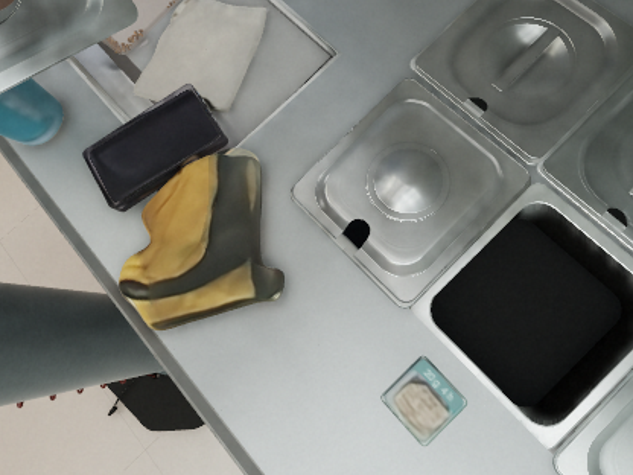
- please estimate depth for the surface at (x=276, y=329)
Give it in inches. No need to be exact. Leave out the unit.
= 15
- What's the camera's distance to the surface at (x=5, y=57), in inches? No need to be exact. Leave out the unit.
= 12
- Roughly how far is the surface at (x=329, y=122) from the surface at (x=464, y=433) in the actual scene, in inches? No need to be exact. Leave out the unit.
= 12
- Determine whether the surface at (x=66, y=171) is positioned at a distance of less than 30 in from the camera. Write 1 for yes and 0 for no.
= 1
- which is deeper the surface at (x=464, y=433) or the surface at (x=329, y=122)
= surface at (x=329, y=122)
- What's the range from the camera to the surface at (x=419, y=209), in inches? No need to be exact. Leave out the unit.
= 15
